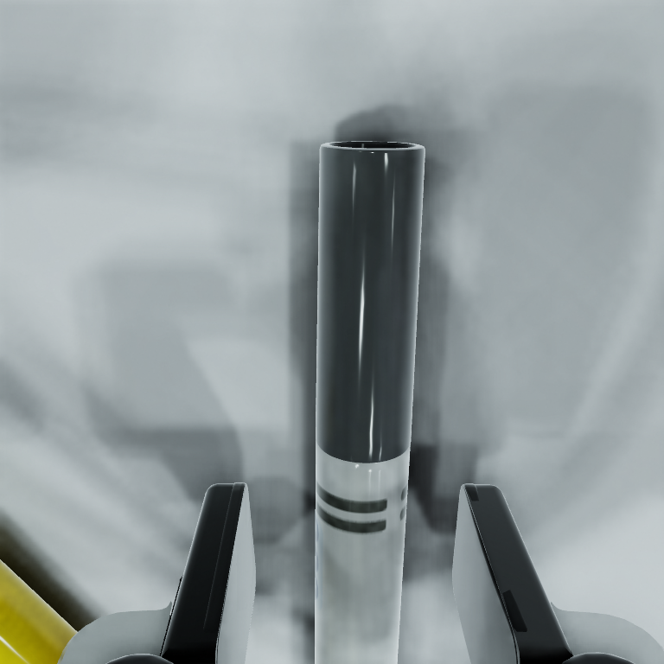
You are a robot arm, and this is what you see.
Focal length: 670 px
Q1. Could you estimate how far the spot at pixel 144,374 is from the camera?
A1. 11.3 centimeters

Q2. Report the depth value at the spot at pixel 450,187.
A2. 10.2 centimeters

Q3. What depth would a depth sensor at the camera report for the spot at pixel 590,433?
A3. 11.7 centimeters

